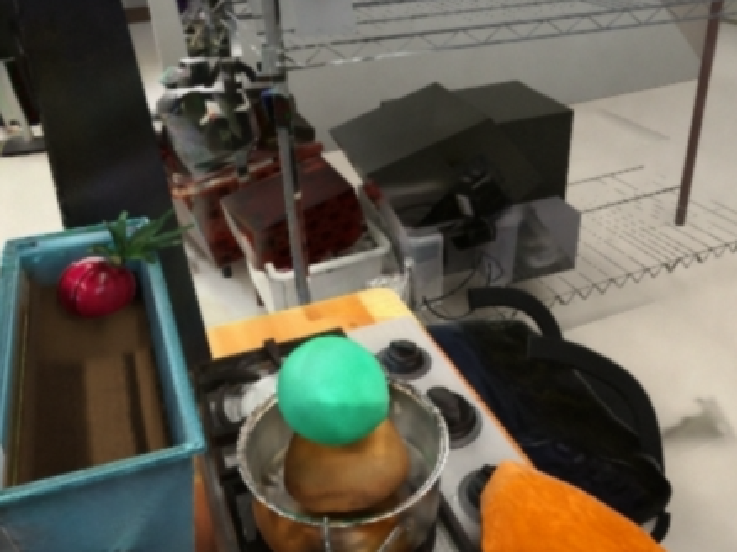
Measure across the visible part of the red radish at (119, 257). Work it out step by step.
Physical size ~ 8.4 cm
Edge pixels: (70, 313), (153, 220)
Size in the image = sqrt((153 - 70)**2 + (313 - 220)**2) = 125 px
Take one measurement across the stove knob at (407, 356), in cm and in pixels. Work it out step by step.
Physical size ~ 3.5 cm
Edge pixels: (382, 356), (423, 356)
Size in the image = 423 - 382 = 41 px
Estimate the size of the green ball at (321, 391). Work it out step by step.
Physical size ~ 6.3 cm
Edge pixels: (275, 391), (388, 391)
Size in the image = 388 - 275 = 113 px
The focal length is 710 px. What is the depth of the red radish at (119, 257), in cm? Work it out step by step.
Distance from the camera = focal length * physical size / size in the image = 710 * 8.4 / 125 = 47.7 cm
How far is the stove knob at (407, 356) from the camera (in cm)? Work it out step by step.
Distance from the camera = focal length * physical size / size in the image = 710 * 3.5 / 41 = 60.6 cm
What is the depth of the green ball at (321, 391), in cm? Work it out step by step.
Distance from the camera = focal length * physical size / size in the image = 710 * 6.3 / 113 = 39.6 cm
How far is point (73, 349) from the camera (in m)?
0.459
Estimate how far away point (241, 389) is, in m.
0.596
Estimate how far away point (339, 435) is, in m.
0.386
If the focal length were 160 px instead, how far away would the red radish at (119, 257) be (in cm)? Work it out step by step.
Distance from the camera = focal length * physical size / size in the image = 160 * 8.4 / 125 = 10.8 cm
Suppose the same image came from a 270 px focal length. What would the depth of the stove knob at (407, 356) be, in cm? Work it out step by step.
Distance from the camera = focal length * physical size / size in the image = 270 * 3.5 / 41 = 23.0 cm
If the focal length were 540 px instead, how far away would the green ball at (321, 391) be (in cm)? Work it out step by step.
Distance from the camera = focal length * physical size / size in the image = 540 * 6.3 / 113 = 30.1 cm
